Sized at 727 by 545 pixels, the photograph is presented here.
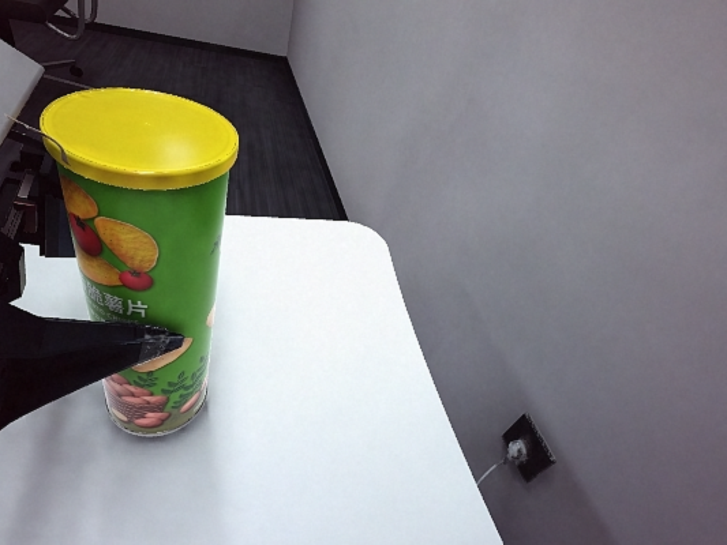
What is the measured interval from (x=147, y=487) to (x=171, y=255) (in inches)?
6.98

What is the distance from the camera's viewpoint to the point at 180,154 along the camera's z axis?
0.491ft

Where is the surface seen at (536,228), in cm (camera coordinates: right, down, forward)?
(29.6, -7.6, 72.3)

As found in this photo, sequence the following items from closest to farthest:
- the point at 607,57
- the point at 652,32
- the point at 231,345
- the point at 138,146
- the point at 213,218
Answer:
the point at 138,146, the point at 213,218, the point at 231,345, the point at 652,32, the point at 607,57

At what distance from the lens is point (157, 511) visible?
0.799ft

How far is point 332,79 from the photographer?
6.415 ft

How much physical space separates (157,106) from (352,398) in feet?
0.856

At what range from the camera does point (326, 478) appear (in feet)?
0.945

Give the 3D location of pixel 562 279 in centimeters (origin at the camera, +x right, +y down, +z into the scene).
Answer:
(31.4, 1.2, 67.0)

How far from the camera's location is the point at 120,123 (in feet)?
0.500

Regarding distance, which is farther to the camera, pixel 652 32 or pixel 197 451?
pixel 652 32

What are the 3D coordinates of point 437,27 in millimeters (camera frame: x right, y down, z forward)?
(185, -624, 1052)

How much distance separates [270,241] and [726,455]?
0.549 m

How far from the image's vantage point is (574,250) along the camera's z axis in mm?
650

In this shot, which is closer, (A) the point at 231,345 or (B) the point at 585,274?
(A) the point at 231,345

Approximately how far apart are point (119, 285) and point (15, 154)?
6.240 feet

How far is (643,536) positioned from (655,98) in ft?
1.828

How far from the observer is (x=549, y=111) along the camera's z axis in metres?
0.706

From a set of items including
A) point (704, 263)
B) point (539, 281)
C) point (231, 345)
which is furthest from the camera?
point (539, 281)

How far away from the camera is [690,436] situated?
498 millimetres

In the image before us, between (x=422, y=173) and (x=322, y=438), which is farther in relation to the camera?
(x=422, y=173)

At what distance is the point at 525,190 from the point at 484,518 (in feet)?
1.937

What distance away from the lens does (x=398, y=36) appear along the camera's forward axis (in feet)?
4.145
